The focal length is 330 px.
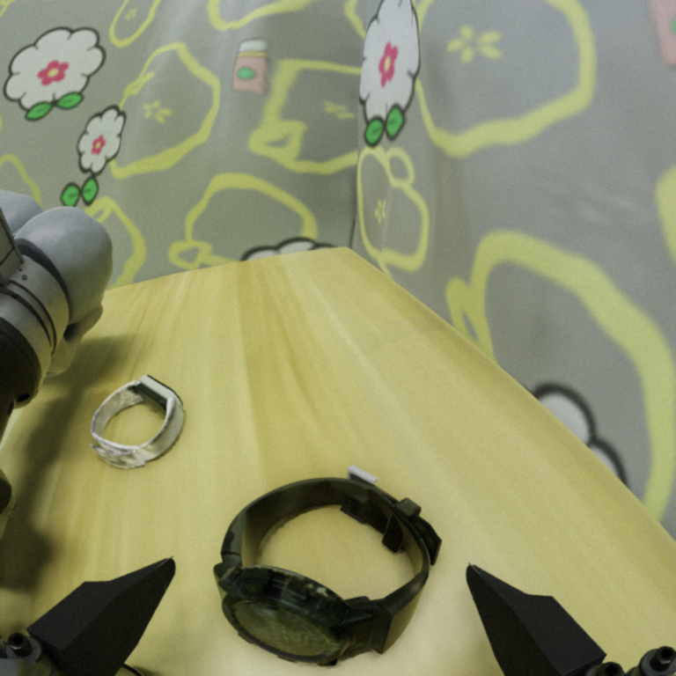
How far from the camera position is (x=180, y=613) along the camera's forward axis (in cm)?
9.2

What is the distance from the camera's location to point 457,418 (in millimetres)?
189

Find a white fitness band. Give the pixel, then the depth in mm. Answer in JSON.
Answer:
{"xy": [115, 400], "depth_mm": 194}

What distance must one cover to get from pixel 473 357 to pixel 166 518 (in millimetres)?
233

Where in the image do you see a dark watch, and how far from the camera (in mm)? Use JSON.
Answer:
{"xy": [270, 595], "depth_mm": 71}

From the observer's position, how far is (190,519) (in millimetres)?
134

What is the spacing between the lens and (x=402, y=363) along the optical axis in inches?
9.49

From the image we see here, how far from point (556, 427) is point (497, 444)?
0.154 feet

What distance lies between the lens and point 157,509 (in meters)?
0.137

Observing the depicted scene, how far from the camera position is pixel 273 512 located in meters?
0.125

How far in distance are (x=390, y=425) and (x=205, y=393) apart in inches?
5.04

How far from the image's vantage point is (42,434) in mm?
172

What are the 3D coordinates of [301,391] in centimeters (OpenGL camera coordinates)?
(-2.4, -3.6, -21.9)

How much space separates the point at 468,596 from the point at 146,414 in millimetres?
217

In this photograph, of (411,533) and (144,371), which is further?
(144,371)

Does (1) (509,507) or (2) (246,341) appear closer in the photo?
(1) (509,507)

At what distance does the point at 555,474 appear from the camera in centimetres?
14.2

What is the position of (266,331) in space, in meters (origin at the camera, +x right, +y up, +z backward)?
(-0.064, 0.006, -0.292)

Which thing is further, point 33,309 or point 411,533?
point 33,309
